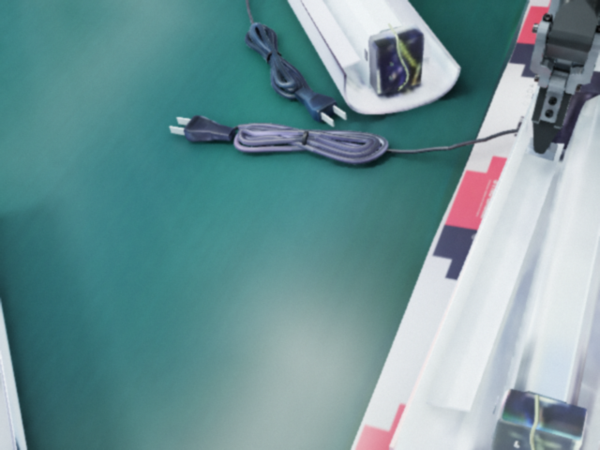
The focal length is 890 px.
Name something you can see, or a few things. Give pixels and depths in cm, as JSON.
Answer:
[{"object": "bundled power cable", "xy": [315, 108], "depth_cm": 74.0}]

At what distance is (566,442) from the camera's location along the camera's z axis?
17.47 inches

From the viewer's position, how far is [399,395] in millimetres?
540

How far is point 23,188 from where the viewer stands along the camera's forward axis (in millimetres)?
744

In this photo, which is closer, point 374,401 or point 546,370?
point 546,370

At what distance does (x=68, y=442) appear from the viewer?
556mm

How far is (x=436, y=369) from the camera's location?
0.518 m

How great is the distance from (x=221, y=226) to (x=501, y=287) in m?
0.224

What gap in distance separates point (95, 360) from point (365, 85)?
1.083ft

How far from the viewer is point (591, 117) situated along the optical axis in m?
0.603

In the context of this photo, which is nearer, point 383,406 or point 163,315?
point 383,406

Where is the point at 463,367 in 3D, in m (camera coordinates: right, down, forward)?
(0.095, 0.082, 0.516)

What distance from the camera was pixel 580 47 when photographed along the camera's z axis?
50.6cm

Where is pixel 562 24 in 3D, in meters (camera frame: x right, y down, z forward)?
(0.149, -0.114, 0.505)

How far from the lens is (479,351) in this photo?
20.53 inches

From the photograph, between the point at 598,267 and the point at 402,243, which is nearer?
the point at 598,267

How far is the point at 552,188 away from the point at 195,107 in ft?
1.059

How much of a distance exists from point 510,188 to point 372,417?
195mm
